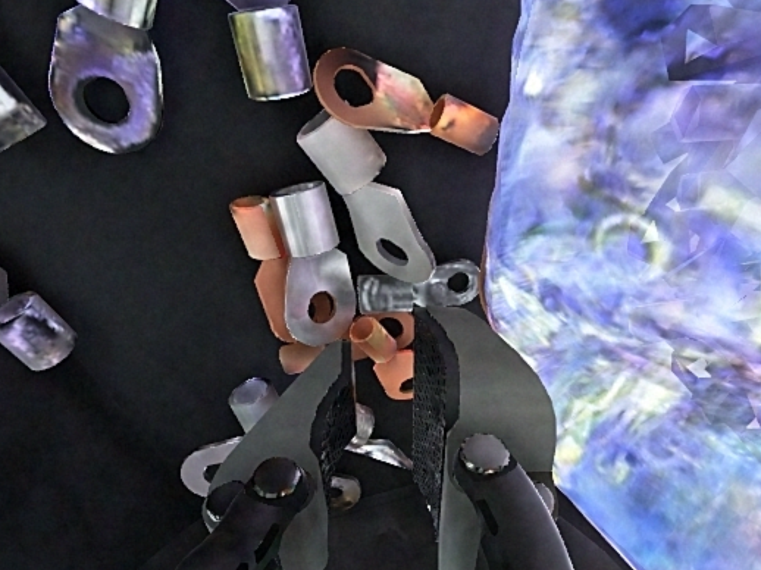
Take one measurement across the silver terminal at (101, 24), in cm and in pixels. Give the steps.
Real size: about 1.8 cm
Opposite edges: (57, 24), (151, 26)
Size in the image = sqrt((151 - 57)^2 + (26 - 24)^2) = 94 px
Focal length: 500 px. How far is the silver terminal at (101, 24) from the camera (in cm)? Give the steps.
Distance = focal length * real size / size in the image = 500 * 1.8 / 94 = 9.6 cm
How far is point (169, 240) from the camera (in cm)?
12.6
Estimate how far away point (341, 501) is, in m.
0.188
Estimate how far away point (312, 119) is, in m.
0.110
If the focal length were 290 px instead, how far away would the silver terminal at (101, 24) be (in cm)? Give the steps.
Distance = focal length * real size / size in the image = 290 * 1.8 / 94 = 5.6 cm
